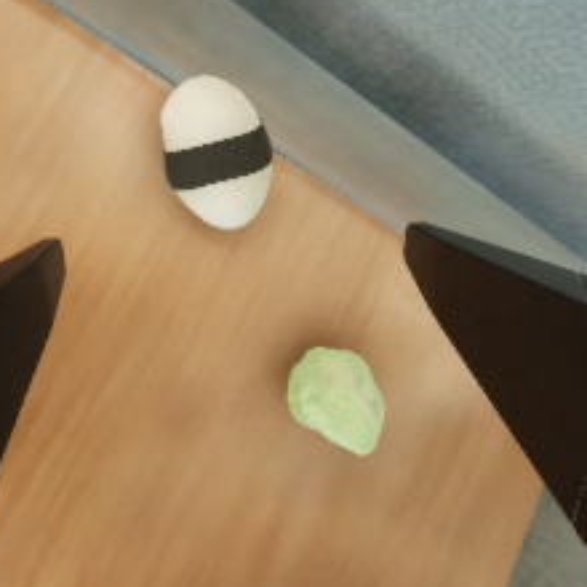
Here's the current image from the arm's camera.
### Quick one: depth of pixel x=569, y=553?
29.7 centimeters

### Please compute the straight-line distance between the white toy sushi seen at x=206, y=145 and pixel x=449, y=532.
22.5 centimeters

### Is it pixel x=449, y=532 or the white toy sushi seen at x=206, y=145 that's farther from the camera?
Pixel x=449, y=532

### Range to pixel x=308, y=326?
20.6 centimeters

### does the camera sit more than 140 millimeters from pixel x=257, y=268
Yes

